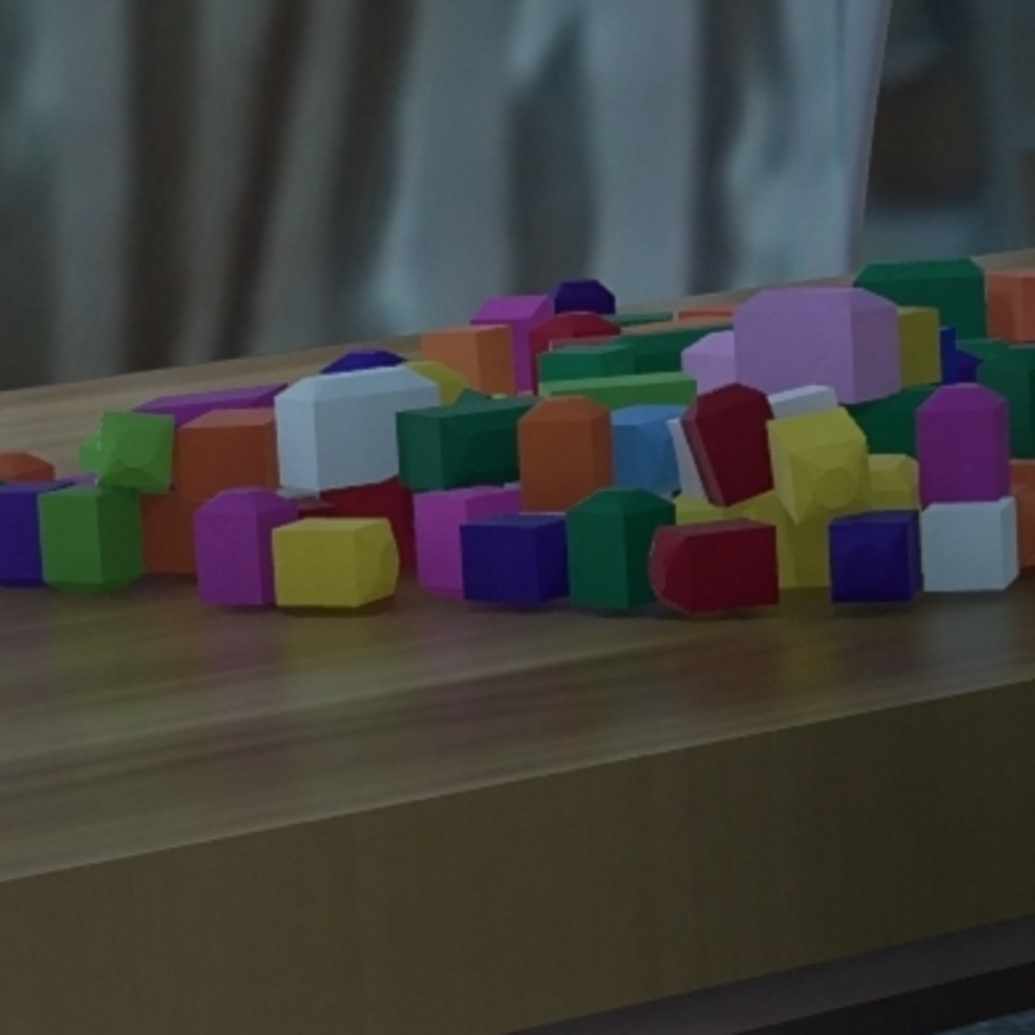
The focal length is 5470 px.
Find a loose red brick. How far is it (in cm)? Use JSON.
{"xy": [743, 566], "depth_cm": 54.9}
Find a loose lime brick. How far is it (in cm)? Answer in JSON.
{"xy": [72, 537], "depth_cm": 59.9}
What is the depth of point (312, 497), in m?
0.596
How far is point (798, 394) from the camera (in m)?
0.571
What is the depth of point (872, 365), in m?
0.584
